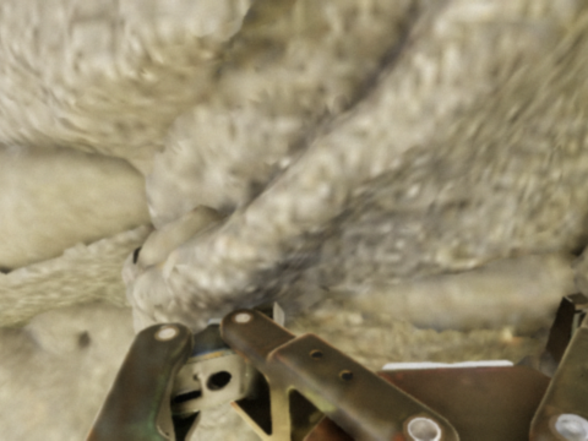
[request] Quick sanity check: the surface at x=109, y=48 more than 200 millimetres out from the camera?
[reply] Nope.
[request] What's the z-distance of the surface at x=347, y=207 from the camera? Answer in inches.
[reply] 3.7 inches from the camera.
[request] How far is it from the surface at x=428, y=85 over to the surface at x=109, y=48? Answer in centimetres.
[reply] 6.3 centimetres
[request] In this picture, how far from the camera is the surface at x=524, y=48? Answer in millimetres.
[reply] Maybe 71 millimetres.
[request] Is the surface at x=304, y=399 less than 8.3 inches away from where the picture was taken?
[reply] Yep.
